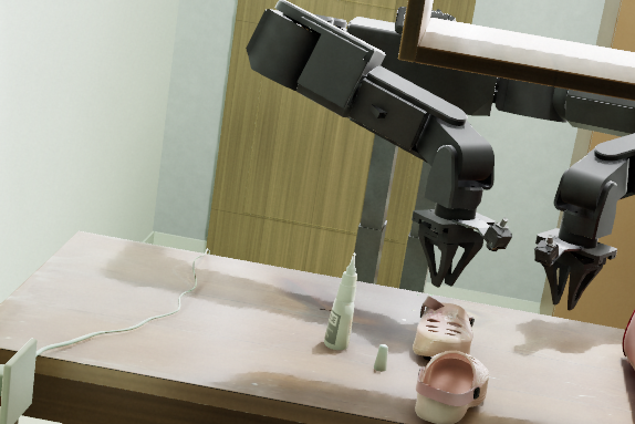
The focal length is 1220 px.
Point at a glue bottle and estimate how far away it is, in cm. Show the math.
Pixel: (344, 295)
Opposite edges: (334, 349), (355, 266)
Apparent size = sqrt((355 - 334)**2 + (349 - 266)**2) = 86 px
True size ~ 11.2 cm
Depth = focal length * true size / apparent size = 1220 * 11.2 / 86 = 158.9 cm
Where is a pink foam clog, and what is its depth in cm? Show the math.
Pixel: (447, 323)
Opposite edges: (418, 325), (472, 337)
Apparent size = sqrt((472 - 418)**2 + (337 - 325)**2) = 55 px
True size ~ 7.3 cm
Depth = focal length * true size / apparent size = 1220 * 7.3 / 55 = 161.9 cm
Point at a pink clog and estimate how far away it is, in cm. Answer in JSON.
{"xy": [460, 374], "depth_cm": 154.9}
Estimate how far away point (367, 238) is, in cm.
225.7
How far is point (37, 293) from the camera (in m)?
1.620
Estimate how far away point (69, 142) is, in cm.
337.2
